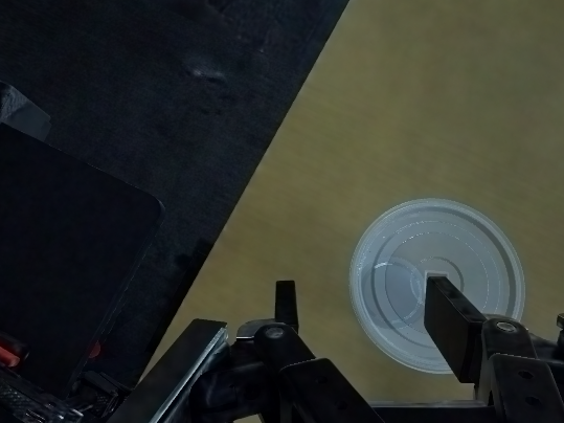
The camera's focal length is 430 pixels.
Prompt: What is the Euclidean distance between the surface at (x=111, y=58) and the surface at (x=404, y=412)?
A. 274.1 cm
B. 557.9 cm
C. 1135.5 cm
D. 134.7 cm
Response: D

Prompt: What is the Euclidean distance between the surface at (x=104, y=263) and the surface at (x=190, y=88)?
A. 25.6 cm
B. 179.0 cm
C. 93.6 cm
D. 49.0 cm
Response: C

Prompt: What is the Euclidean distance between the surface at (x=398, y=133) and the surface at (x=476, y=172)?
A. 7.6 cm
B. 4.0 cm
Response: A

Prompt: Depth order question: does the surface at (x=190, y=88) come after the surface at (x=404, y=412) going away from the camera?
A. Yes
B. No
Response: A

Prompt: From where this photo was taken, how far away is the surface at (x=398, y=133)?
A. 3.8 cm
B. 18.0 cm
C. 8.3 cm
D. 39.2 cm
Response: D

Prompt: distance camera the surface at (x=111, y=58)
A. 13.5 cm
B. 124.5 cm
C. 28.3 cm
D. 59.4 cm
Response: B

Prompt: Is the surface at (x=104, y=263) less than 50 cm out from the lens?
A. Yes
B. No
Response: A

